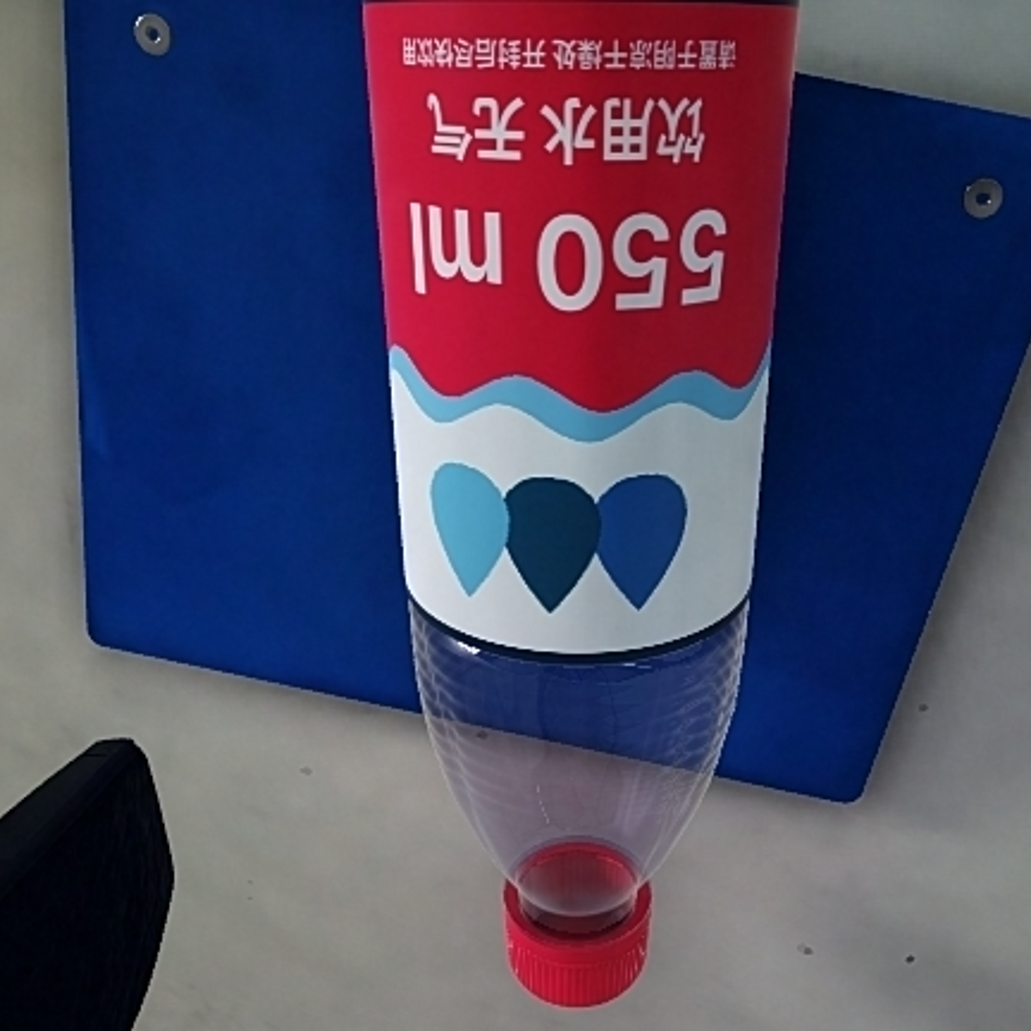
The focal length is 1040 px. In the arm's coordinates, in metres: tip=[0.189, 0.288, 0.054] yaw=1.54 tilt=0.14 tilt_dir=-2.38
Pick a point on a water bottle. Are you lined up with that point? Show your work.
Water bottle: at (557, 745)
Where the gripper would land: (639, 614)
Gap right in the picture ≈ -0.013 m
Gap up in the picture ≈ -0.024 m
Picture right, in the arm's axes = (cos(yaw), sin(yaw)) = (cos(1.54), sin(1.54)) = (0.031, 1.000)
Picture up, in the arm's axes = (-sin(yaw), cos(yaw)) = (-1.000, 0.031)
Move = gap right × picture right + gap up × picture up = -0.013 × (0.031, 1.000) + (-0.024) × (-1.000, 0.031) = (0.024, -0.014) m
New position = tip + move = (0.189, 0.288) + (0.024, -0.014) = (0.213, 0.274) m
Length of the move = √(0.024² + (-0.014)²) = 0.028 m
Lined up (within 0.02 m)? 0.028 ≥ 0.02, so no
